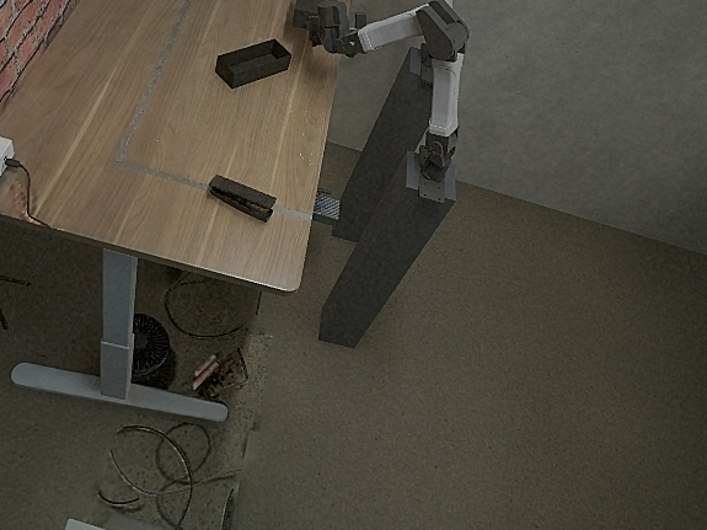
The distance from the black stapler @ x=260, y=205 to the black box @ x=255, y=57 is 0.58m.
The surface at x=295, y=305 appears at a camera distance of 2.33m.
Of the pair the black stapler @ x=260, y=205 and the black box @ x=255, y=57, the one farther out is the black box.
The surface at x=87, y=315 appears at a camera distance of 2.05m.
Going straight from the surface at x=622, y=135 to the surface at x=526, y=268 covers 0.71m.
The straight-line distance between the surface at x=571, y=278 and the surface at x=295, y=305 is 1.34m.
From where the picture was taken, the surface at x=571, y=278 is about 2.89m away.
